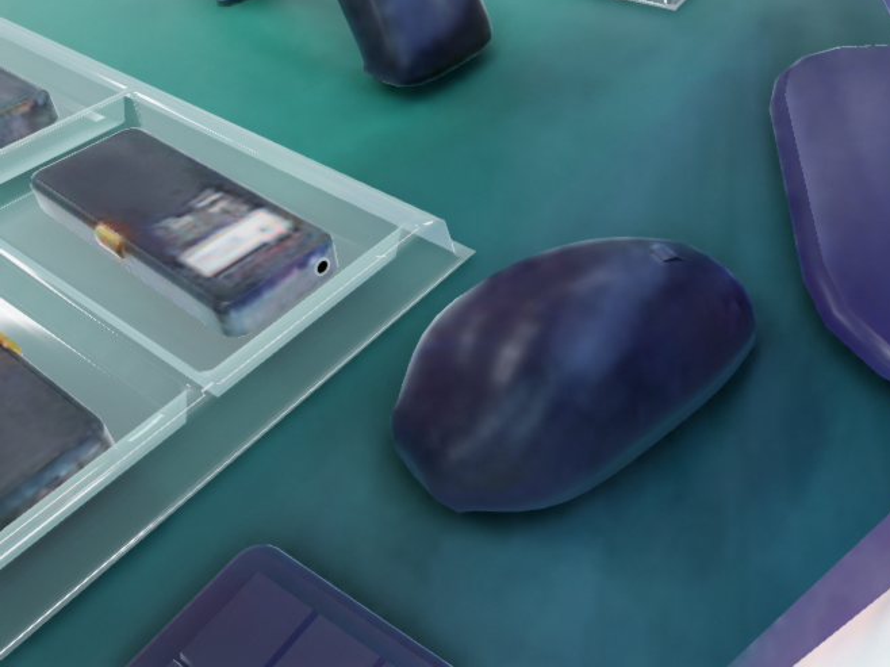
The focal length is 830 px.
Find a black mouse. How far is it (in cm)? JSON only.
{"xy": [522, 382], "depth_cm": 20.1}
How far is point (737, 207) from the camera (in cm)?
30.6
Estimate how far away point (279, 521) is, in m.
0.210
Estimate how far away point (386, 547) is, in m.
0.204
